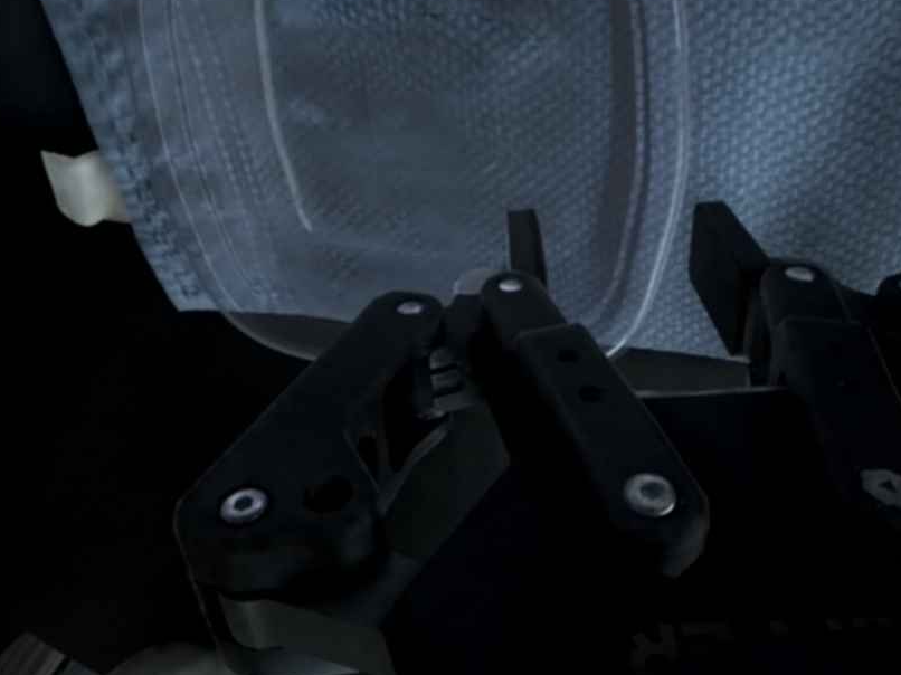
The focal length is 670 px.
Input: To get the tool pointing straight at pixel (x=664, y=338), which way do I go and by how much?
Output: Needs 47 mm right and 90 mm down to point at pixel (x=664, y=338).
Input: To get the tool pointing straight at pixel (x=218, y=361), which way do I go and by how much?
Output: Needs 178 mm left and 144 mm down to point at pixel (x=218, y=361).
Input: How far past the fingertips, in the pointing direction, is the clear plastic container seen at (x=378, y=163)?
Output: 106 mm from the fingertips.
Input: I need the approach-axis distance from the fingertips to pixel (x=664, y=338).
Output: About 91 mm along the axis.
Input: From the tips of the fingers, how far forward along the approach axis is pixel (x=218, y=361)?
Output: 150 mm along the approach axis.
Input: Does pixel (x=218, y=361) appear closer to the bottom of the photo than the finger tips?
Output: Yes.
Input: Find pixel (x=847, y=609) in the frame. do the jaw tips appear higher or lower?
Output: The jaw tips are higher in the frame.
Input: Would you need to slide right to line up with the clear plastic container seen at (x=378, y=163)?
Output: no
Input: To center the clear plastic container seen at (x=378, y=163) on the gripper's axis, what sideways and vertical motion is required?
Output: To line the gripper up with the clear plastic container seen at (x=378, y=163) in its own frame, it should move 74 mm left and 16 mm down.
